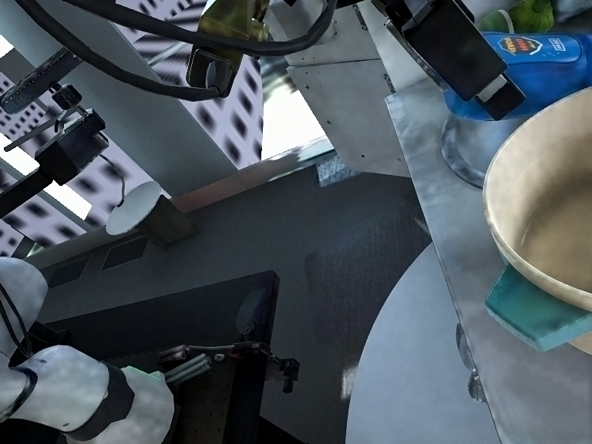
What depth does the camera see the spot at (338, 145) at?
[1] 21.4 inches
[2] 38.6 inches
[2]
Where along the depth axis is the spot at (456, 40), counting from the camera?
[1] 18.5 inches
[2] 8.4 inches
[2]
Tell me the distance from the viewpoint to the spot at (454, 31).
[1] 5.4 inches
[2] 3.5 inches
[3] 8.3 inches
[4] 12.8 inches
[3]
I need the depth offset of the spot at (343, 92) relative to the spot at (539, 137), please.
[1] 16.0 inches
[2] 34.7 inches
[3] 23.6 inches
[3]
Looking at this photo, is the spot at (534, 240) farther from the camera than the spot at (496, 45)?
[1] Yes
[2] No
[2]
